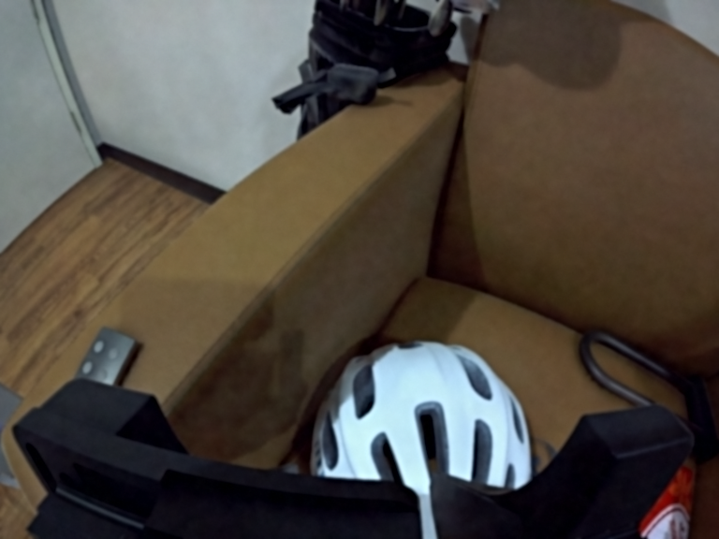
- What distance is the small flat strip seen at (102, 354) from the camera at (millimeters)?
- Approximately 174 mm.
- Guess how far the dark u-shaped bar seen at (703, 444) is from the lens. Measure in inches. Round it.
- 12 in.
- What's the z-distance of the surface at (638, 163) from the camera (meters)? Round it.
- I'd say 0.32 m.
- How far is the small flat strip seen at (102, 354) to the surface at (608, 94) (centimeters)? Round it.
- Looks like 51 cm.
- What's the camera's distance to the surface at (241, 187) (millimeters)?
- Close to 278 mm.
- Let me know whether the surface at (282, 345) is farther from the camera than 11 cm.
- Yes
